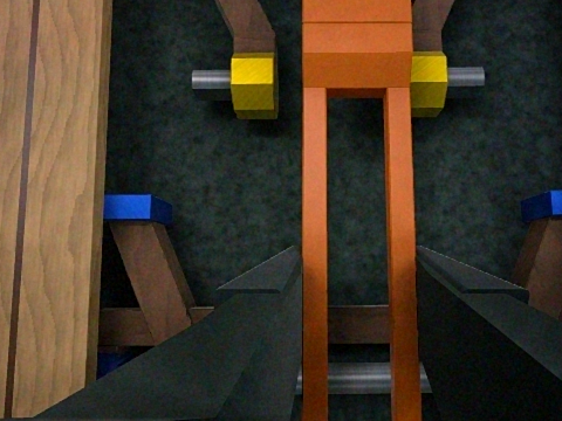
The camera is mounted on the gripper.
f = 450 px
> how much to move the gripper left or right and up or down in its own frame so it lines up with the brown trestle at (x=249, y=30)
1.0 inches to the left, 2.0 inches up.
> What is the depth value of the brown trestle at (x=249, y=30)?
~4.5 inches.
